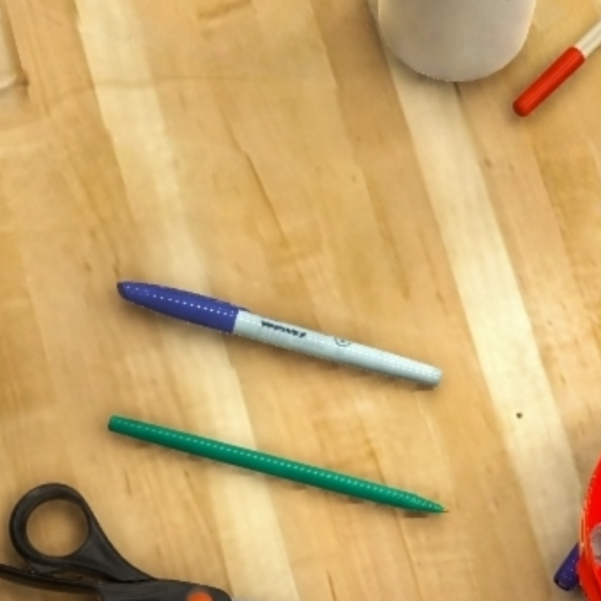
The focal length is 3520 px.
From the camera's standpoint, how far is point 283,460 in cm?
149.5

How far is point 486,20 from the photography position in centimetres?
153.7

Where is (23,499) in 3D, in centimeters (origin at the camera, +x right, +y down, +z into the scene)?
(-11.6, 8.3, 147.6)

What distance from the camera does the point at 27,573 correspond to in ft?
4.778

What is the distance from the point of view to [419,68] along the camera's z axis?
158.1cm

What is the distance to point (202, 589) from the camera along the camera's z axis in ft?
4.787

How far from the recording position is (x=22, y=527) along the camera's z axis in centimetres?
147.3

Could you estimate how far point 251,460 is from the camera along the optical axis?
149.4cm

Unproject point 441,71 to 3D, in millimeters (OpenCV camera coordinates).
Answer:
(63, -103, 1577)

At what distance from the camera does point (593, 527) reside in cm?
145.3

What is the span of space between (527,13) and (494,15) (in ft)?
0.096

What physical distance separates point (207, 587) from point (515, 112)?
27.6 cm

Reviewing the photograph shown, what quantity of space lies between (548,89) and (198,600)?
29.8cm

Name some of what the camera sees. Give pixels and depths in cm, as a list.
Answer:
- thin green pen (170, 439): 149.7 cm
- black scissors (152, 596): 145.7 cm
